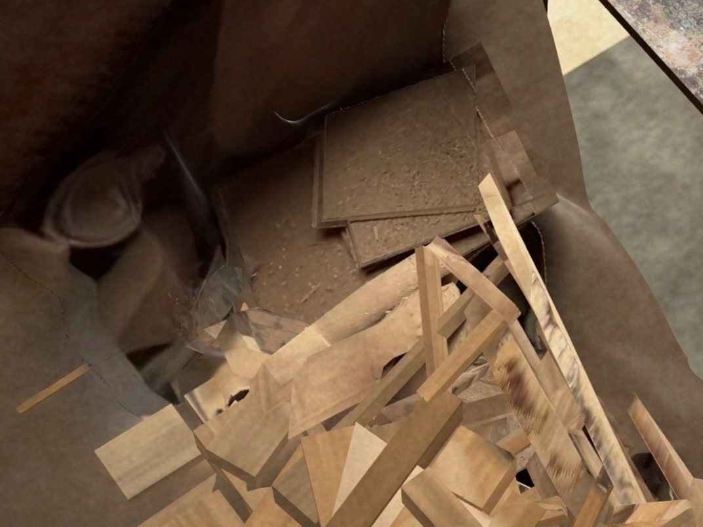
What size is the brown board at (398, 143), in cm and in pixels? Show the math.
Physical size ≈ 23.2 cm
Edges: (324, 151), (477, 135)
Size in the image = √((477 − 324)² + (151 − 135)²) = 154 px
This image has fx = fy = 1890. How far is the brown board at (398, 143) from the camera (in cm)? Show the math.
Depth = focal length × physical size / size in the image = 1890 × 23.2 / 154 = 284.7 cm
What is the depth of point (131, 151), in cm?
267.6
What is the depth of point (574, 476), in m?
2.214
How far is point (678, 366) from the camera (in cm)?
306.2
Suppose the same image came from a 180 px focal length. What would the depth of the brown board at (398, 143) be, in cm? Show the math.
Depth = focal length × physical size / size in the image = 180 × 23.2 / 154 = 27.1 cm
